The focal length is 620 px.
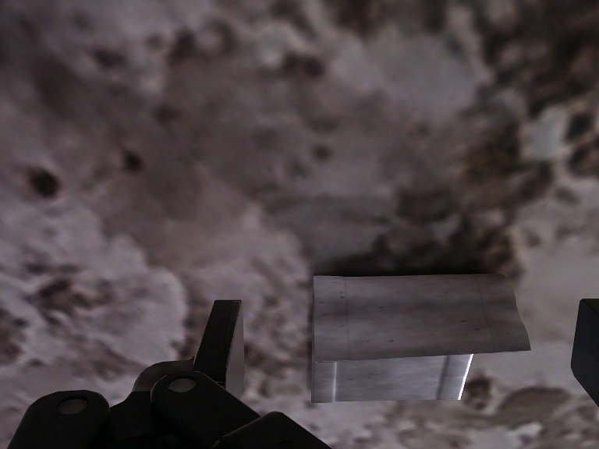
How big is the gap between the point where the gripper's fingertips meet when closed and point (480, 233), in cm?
3.2

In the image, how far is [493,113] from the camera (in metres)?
0.15

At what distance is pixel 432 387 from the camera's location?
0.721 feet

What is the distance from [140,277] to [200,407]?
3.50 inches

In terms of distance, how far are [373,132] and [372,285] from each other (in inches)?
1.73

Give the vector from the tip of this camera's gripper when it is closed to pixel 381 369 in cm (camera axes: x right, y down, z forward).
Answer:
(0.0, 2.5, 4.1)

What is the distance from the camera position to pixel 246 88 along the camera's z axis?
0.484 feet

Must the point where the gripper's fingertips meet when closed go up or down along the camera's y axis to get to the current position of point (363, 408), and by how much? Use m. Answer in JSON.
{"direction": "down", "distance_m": 0.044}

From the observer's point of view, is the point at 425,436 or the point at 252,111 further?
the point at 425,436

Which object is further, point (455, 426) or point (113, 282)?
point (455, 426)

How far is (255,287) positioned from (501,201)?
3.00 inches

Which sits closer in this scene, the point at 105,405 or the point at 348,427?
the point at 105,405

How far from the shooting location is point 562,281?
18.9 centimetres

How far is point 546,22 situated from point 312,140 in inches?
2.36

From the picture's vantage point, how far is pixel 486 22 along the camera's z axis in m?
0.14

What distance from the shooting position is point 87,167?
0.532ft

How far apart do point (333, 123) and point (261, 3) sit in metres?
0.03

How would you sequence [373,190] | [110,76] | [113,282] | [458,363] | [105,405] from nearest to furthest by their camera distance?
[105,405] → [110,76] → [373,190] → [113,282] → [458,363]

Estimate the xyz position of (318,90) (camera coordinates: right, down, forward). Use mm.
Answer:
(5, -32, 148)

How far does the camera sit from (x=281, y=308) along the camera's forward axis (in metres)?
0.20

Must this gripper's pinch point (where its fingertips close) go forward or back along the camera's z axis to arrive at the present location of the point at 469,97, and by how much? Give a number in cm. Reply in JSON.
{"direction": "back", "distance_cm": 2.3}

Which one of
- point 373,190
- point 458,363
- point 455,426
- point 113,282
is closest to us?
point 373,190

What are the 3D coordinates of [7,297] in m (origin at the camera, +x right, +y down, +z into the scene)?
(-0.091, 0.023, 0.193)

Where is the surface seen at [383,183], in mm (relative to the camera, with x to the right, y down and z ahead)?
(22, -11, 165)

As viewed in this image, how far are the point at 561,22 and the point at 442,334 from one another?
0.08 metres

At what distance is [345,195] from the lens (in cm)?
16.8

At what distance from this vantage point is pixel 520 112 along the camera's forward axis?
151 millimetres
